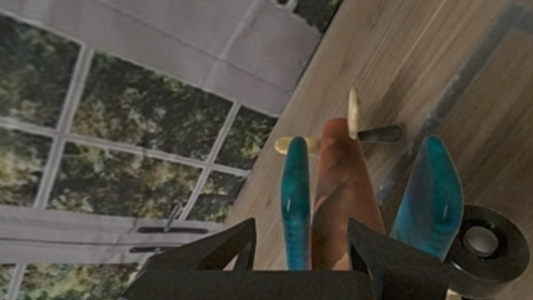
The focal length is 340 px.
[request] How should I move, left or right, to get my gripper in line with point (173, 28)?
[reply] left
[request] How should I move, left or right, to get my gripper in line with point (182, 26)?
[reply] left
[request] Along the approach axis only, how far from the fingertips to point (173, 28)? No need to be exact.
[reply] 32 cm
[request] In the wrist cam, what up/down offset separates the end effector's pointing axis from point (182, 26)? No need to be exact.
[reply] up by 9 cm
